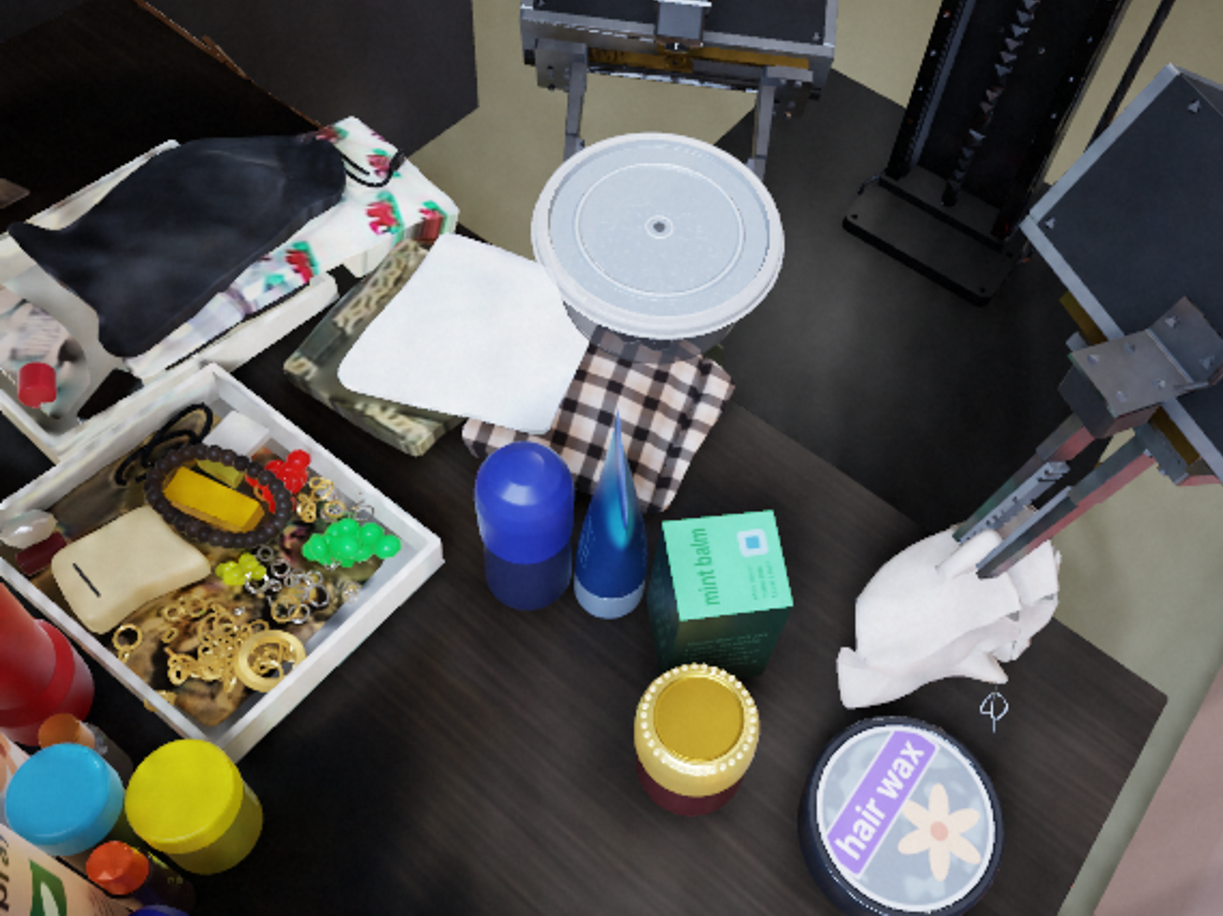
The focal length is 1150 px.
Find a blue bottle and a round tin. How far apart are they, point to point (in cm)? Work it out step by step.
Blue bottle: at (512, 579), depth ≈ 52.5 cm
Round tin: at (940, 843), depth ≈ 48.4 cm
Gap in the image plane ≈ 21.4 cm
Depth gap = 52.5 - 48.4 = 4.1 cm
Straight-line distance = √(gap in the image plane² + depth gap²) = √(21.4² + 4.1²) = 21.8 cm
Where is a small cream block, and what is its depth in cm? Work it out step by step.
Position in the image: (91, 583)
Edge pixels: (106, 525), (148, 600)
Apparent size = √((148 - 106)² + (600 - 525)²) = 86 px
Real size ≈ 4.0 cm
Distance from the camera = focal length · real size / apparent size = 1150 · 4.0 / 86 = 53.5 cm
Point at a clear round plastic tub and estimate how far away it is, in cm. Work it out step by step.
Position in the image: (682, 233)
Edge pixels: (573, 322), (736, 159)
Apparent size = √((736 - 573)² + (322 - 159)²) = 231 px
Real size ≈ 11.1 cm
Distance from the camera = focal length · real size / apparent size = 1150 · 11.1 / 231 = 55.3 cm
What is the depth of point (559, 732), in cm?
52.3
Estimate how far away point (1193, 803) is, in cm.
100.7
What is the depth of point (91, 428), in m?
0.56
